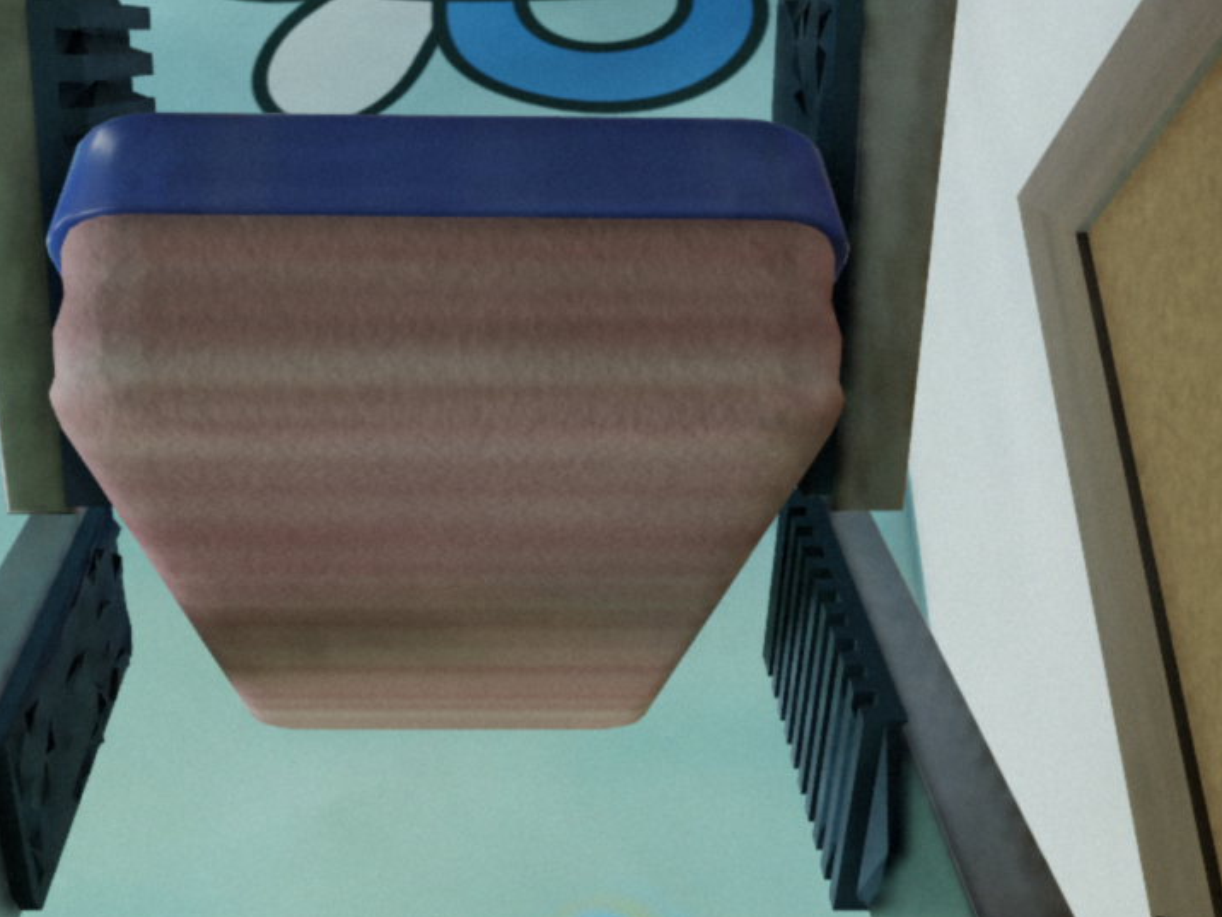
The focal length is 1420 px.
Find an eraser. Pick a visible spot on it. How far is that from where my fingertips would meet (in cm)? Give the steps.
Where the fingertips would meet: at (452, 575), depth ≈ 16.8 cm
Eraser: at (465, 422), depth ≈ 9.2 cm
Ahead = object depth - fingertip depth = 9.2 - 16.8 = -7.6 cm
Right of the fingertips ≈ 0.3 cm
Down from the fingertips ≈ -1.9 cm
Total distance = √(ahead² + right² + down²) = √((-7.6)² + 0.3² + (-1.9)²) = 7.8 cm
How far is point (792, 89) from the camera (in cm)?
12.1
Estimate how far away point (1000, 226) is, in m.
0.378
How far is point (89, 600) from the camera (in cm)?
15.3
